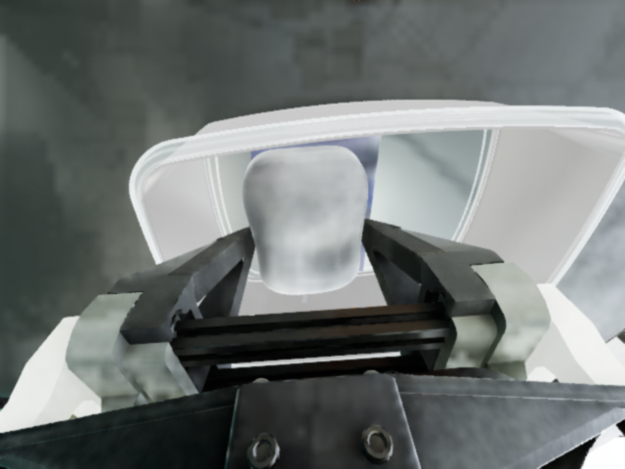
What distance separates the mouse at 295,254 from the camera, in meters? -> approx. 0.13m
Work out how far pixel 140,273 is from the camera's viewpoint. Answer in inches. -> approx. 4in
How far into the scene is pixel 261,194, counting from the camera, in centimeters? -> approx. 12cm
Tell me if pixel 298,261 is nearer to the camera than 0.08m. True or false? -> false
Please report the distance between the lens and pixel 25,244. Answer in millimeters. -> approx. 194mm
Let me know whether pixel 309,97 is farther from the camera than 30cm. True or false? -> false
